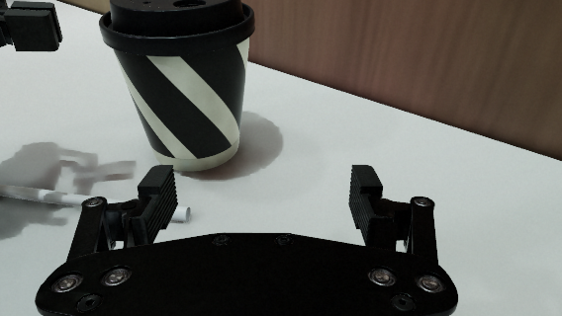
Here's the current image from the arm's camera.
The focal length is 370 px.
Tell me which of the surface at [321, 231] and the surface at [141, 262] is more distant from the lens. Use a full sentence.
Between the surface at [321, 231] and the surface at [141, 262], the one lying at greater depth is the surface at [321, 231].
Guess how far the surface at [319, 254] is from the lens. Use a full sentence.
As far as I can tell, the surface at [319, 254] is 9.0 cm from the camera.
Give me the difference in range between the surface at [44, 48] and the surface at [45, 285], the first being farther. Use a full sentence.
Measured from the camera, the surface at [44, 48] sits behind the surface at [45, 285] by 10.4 cm.
